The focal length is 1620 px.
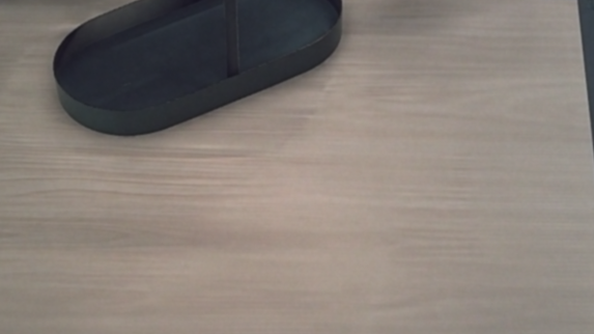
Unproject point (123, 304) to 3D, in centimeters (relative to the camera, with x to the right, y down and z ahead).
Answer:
(-14.7, 11.6, 136.6)

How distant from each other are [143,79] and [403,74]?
25.1cm

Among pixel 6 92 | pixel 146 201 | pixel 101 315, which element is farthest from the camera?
pixel 6 92

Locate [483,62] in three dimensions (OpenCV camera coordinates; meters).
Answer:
(0.180, -0.101, 1.567)

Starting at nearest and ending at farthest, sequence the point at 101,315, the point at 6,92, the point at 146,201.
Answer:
the point at 101,315, the point at 146,201, the point at 6,92

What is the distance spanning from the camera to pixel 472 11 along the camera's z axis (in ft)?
5.318

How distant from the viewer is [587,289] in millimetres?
1365

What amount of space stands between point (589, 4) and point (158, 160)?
48.0 centimetres

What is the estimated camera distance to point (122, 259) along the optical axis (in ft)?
4.596

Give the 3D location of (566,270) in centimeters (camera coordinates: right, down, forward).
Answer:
(22.9, 8.8, 138.1)

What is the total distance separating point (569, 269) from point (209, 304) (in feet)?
1.009

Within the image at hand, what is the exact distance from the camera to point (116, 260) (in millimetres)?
1400

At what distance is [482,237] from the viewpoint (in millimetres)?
1409

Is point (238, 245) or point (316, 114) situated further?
point (316, 114)

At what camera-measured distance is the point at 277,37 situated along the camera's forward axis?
1599mm

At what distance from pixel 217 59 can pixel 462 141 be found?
0.851ft

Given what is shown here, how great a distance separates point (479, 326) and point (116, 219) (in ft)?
1.103

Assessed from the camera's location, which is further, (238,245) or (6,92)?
(6,92)

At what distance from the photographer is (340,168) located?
1472 mm

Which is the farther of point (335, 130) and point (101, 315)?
point (335, 130)

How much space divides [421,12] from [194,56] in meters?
0.233

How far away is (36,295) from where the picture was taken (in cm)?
137.5

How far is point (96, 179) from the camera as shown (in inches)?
57.86
